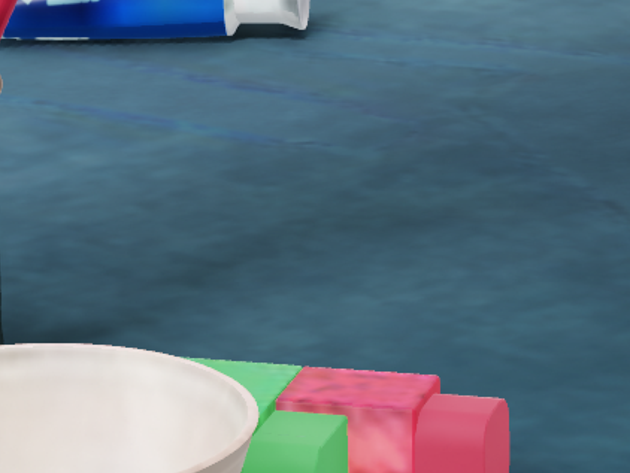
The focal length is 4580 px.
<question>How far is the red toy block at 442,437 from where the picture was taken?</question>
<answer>3.9ft</answer>
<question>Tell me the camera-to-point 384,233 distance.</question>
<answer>4.8ft</answer>
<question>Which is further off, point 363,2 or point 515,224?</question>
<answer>point 363,2</answer>
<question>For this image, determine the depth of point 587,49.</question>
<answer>5.5ft</answer>
